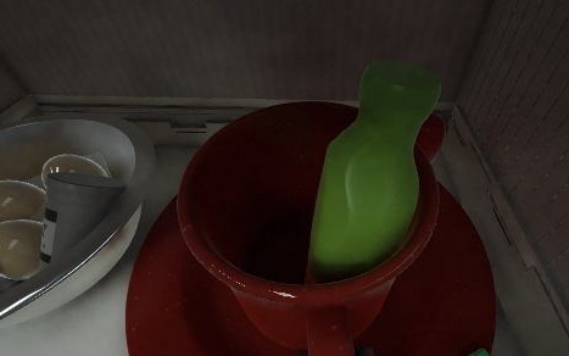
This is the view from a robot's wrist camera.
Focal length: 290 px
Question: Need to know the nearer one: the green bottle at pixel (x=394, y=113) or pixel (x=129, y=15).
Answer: The green bottle at pixel (x=394, y=113)

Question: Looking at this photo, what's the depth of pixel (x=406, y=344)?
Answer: About 6.8 inches

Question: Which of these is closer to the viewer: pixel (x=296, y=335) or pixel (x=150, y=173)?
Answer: Pixel (x=296, y=335)

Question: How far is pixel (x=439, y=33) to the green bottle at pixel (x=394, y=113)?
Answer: About 9.0 inches

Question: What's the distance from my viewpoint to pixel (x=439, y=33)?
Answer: About 9.0 inches

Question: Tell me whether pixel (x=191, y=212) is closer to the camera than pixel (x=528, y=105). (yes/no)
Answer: Yes

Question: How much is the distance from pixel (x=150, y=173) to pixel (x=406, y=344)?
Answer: About 8.1 inches

